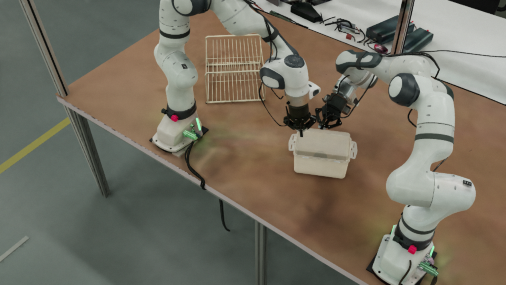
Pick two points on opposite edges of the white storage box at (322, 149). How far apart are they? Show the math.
Actual span ≈ 18.4 cm
Endpoints: (319, 175), (325, 129)
Span in pixels = √((325 - 319)² + (175 - 129)²) = 46 px
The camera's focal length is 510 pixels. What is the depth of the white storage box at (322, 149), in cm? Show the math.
Distance from the camera = focal length × actual span / span in pixels = 510 × 18.4 / 46 = 204.0 cm
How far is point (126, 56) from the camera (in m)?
2.620
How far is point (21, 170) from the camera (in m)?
3.036
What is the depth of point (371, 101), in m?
2.360
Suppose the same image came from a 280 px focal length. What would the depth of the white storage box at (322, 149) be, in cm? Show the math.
Distance from the camera = focal length × actual span / span in pixels = 280 × 18.4 / 46 = 112.0 cm
